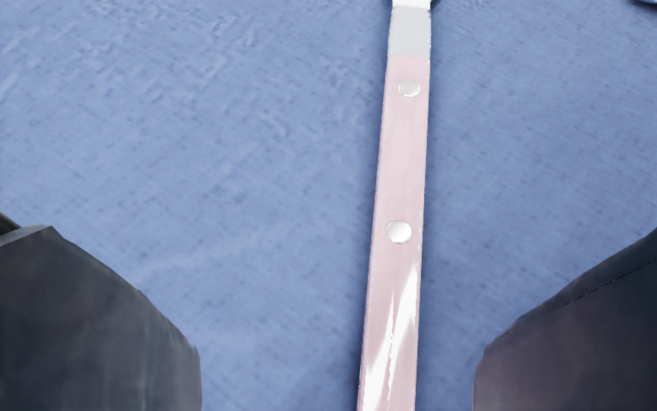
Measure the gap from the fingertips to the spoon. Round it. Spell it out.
Nine centimetres
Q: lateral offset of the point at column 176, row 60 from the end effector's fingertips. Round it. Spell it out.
Left by five centimetres
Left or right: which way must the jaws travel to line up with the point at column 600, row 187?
Right
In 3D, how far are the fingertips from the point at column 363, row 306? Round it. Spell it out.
Seven centimetres
